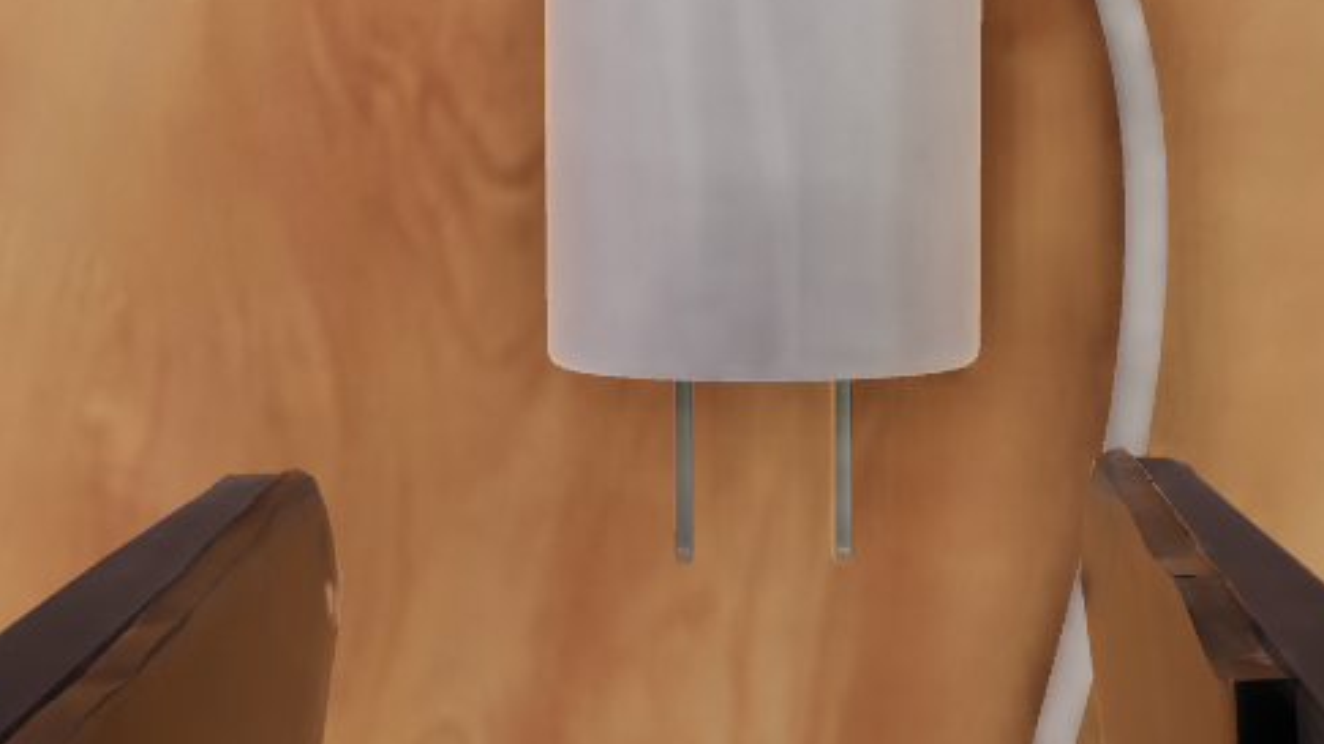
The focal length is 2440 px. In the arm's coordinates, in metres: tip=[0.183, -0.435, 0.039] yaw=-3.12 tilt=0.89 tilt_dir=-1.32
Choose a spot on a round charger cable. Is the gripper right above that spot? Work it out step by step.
Round charger cable: pixel (1137, 377)
Spot straight below the gripper: (879, 376)
Error right in the image ≈ 0.016 m
Error up in the image ≈ -0.001 m
Image right, in the arm's axes = (cos(yaw), sin(yaw)) = (cos(-3.12), sin(-3.12)) = (-1.000, -0.022)
Image up, in the arm's axes = (-sin(yaw), cos(yaw)) = (0.022, -1.000)
Move = error right × image right + error up × image up = 0.016 × (-1.000, -0.022) + (-0.001) × (0.022, -1.000) = (-0.016, 0.001) m
Goal = tip + move = (0.183, -0.435) + (-0.016, 0.001) = (0.167, -0.434) m
Distance to move = √((-0.016)² + 0.001²) = 0.016 m
Lined up (within 0.02 m)? 0.016 < 0.02, so yes
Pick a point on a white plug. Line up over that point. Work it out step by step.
White plug: pixel (785, 143)
Spot straight below the gripper: (879, 376)
Error right in the image ≈ -0.006 m
Error up in the image ≈ 0.018 m
Image right, in the arm's axes = (cos(yaw), sin(yaw)) = (cos(-3.12), sin(-3.12)) = (-1.000, -0.022)
Image up, in the arm's axes = (-sin(yaw), cos(yaw)) = (0.022, -1.000)
Move = error right × image right + error up × image up = -0.006 × (-1.000, -0.022) + 0.018 × (0.022, -1.000) = (0.006, -0.018) m
Goal = tip + move = (0.183, -0.435) + (0.006, -0.018) = (0.189, -0.453) m
Distance to move = √(0.006² + (-0.018)²) = 0.019 m
Already lined up (within 0.02 m)? 0.019 < 0.02, so yes
